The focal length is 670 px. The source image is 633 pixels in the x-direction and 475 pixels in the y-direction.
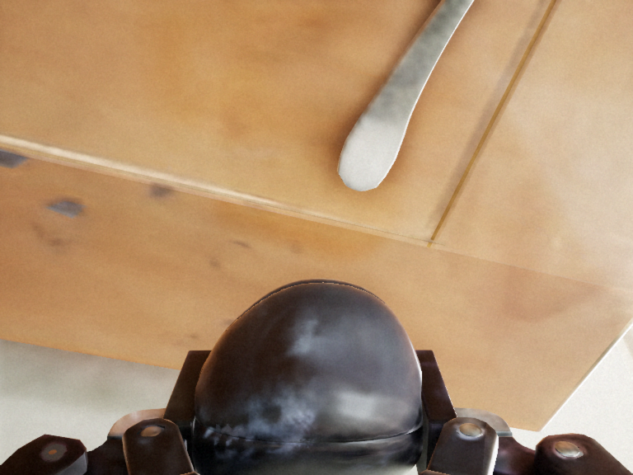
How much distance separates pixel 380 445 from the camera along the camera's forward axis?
5.69 inches

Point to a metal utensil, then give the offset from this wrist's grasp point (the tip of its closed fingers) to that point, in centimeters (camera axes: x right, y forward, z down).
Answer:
[378, 124], offset (1.8, -1.6, -6.9)

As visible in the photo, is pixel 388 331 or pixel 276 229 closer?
pixel 388 331

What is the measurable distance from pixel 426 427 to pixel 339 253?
69 mm

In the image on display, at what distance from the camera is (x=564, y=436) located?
0.452ft

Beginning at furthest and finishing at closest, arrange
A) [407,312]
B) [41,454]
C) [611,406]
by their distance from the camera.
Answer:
1. [611,406]
2. [407,312]
3. [41,454]

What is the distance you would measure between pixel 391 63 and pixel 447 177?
39mm

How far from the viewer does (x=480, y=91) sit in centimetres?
17.2

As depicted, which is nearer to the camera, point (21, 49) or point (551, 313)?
point (21, 49)

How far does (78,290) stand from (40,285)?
1.2 centimetres

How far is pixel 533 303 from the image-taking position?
221mm

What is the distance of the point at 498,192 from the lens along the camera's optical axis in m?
0.192

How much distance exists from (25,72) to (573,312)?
18.2 cm

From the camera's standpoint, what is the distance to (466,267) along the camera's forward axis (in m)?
0.211

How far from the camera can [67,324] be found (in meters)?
0.225

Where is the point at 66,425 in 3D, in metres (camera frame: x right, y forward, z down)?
(-0.095, 0.254, 0.072)

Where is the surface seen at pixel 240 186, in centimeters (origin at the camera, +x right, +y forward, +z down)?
(-2.2, 19.0, -1.4)

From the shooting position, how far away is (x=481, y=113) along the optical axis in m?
0.176
